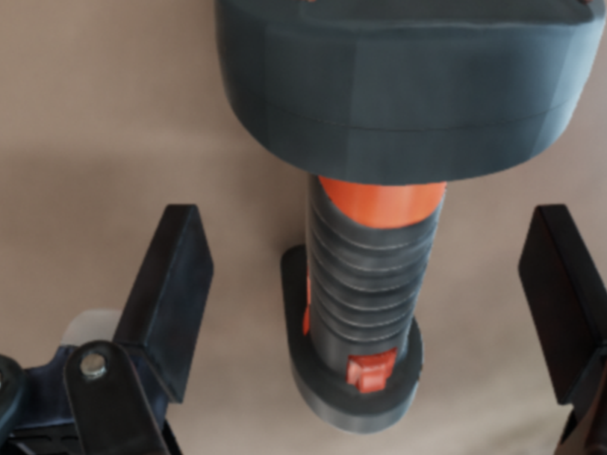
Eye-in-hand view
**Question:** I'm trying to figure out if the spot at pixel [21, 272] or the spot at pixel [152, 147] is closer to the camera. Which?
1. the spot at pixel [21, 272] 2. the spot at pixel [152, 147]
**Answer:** 2. the spot at pixel [152, 147]

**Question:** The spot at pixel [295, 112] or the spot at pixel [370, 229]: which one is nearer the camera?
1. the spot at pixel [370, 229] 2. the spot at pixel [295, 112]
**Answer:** 2. the spot at pixel [295, 112]

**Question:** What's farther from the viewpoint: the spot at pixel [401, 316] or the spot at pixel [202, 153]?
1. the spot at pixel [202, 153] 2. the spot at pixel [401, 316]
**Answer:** 1. the spot at pixel [202, 153]

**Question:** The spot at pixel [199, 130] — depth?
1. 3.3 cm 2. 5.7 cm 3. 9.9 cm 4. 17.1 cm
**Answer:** 4. 17.1 cm

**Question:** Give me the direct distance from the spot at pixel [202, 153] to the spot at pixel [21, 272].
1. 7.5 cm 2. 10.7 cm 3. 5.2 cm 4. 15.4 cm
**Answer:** 2. 10.7 cm

